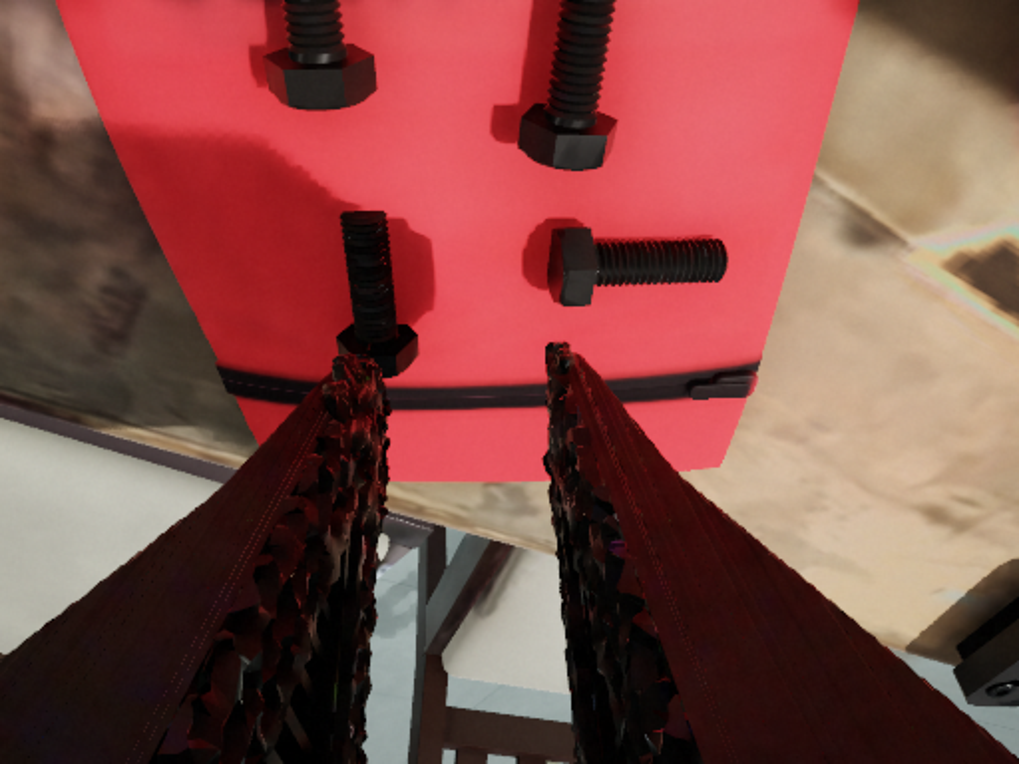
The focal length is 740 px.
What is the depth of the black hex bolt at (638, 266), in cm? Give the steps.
True size ≈ 3.1 cm
Opposite edges: (547, 266), (727, 266)
Apparent size = 727 − 547 = 180 px
Depth = focal length × true size / apparent size = 740 × 3.1 / 180 = 12.7 cm
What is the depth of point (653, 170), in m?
0.12
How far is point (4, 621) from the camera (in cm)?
74.5
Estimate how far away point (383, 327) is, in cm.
13.1
